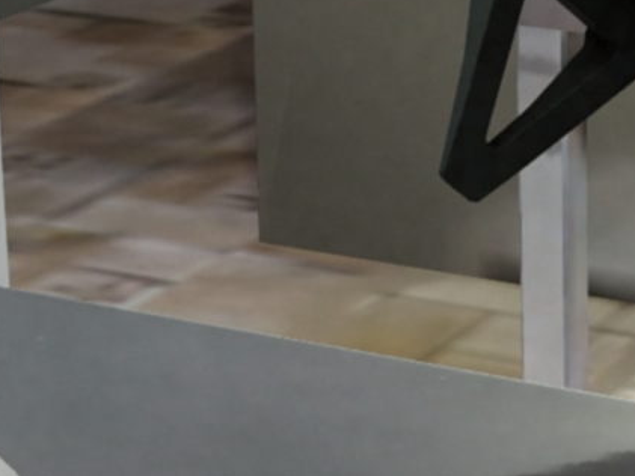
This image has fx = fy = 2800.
The distance from the camera to the surface at (x=210, y=360) is 90.9 cm.
The camera is separated from the surface at (x=139, y=338) by 93.0 cm.
Between the surface at (x=86, y=353) and the surface at (x=552, y=256), the one closer to the camera is the surface at (x=86, y=353).
The estimated depth of the surface at (x=175, y=430) from the camera is 85.3 cm.
Measured from the camera, the surface at (x=356, y=445) is 83.9 cm away.
